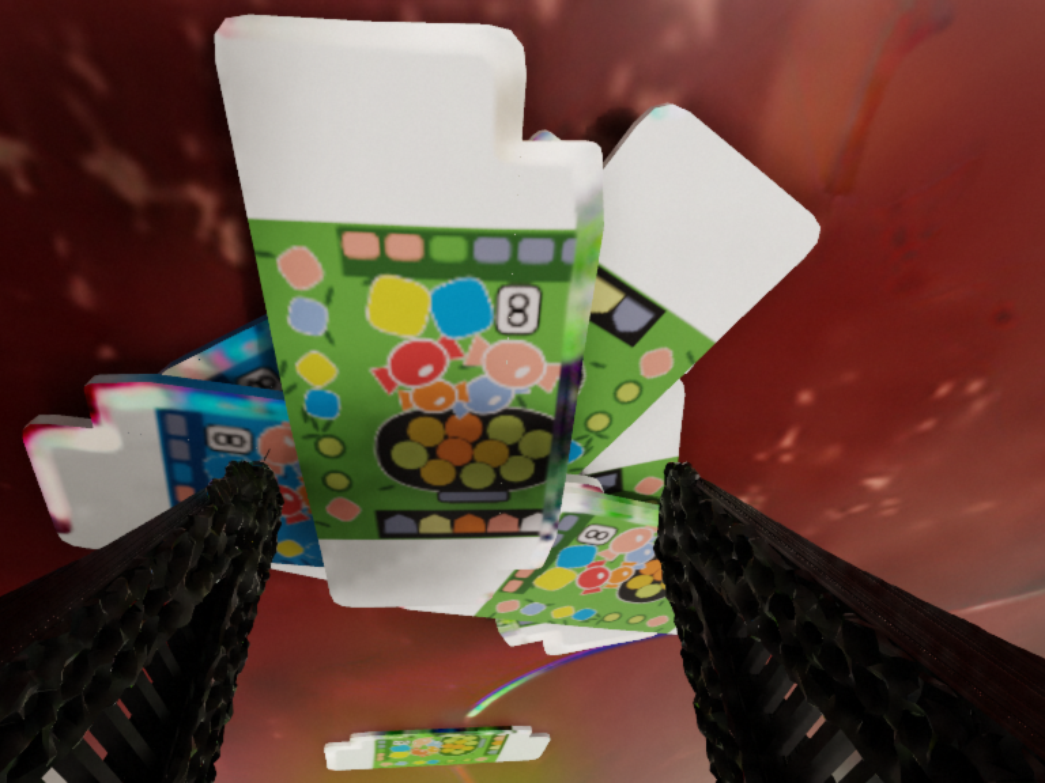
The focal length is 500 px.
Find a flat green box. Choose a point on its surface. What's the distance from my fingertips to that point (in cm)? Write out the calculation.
Where the fingertips would meet: at (464, 489), depth: about 10.0 cm
Flat green box: at (393, 167), depth: about 8.1 cm
Forward = object depth - fingertip depth = 8.1 - 10.0 = -1.9 cm
Right of the fingertips: about -1.2 cm
Down from the fingertips: about -5.5 cm
Distance = sqrt(forward^2 + right^2 + down^2) = sqrt((-1.9)^2 + (-1.2)^2 + (-5.5)^2) = 5.9 cm
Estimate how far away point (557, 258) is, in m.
0.089
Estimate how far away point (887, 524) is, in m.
0.177
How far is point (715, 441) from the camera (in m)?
0.143
